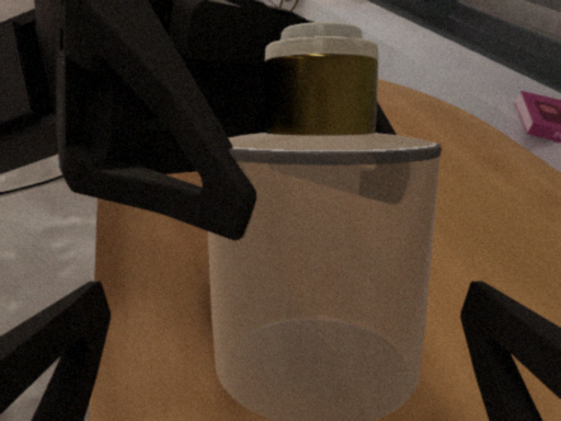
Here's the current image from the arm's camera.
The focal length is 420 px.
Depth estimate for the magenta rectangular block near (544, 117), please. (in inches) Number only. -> 30.2
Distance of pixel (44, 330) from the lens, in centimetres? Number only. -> 8.8
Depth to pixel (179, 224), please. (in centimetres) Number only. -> 32.8
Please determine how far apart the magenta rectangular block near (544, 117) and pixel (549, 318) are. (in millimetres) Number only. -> 594
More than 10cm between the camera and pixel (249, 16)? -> yes
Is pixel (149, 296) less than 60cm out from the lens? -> yes
